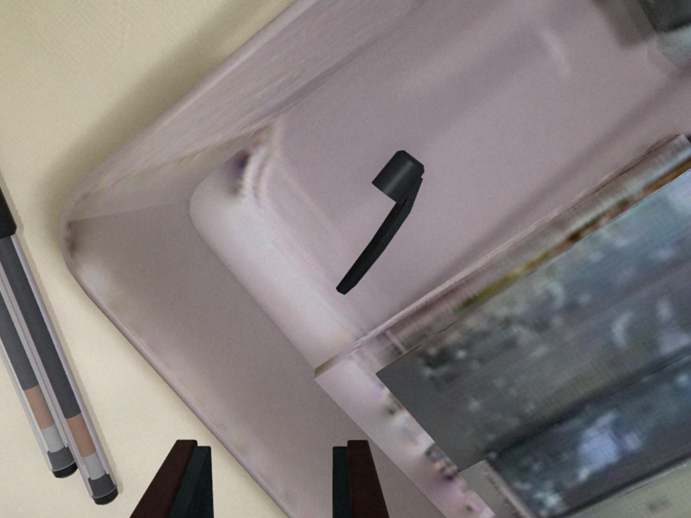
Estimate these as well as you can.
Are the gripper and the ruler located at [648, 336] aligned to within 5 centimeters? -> no
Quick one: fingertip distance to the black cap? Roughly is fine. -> 11 centimeters
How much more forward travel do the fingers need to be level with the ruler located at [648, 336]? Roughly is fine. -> 7 centimeters
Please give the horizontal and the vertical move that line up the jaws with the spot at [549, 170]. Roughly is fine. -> right: 8 centimeters, then up: 6 centimeters
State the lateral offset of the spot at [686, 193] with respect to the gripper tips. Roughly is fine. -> right: 11 centimeters
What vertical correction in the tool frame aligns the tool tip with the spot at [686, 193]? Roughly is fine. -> up: 5 centimeters
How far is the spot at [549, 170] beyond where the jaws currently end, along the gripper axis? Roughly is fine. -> 10 centimeters
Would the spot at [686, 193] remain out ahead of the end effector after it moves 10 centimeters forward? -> no
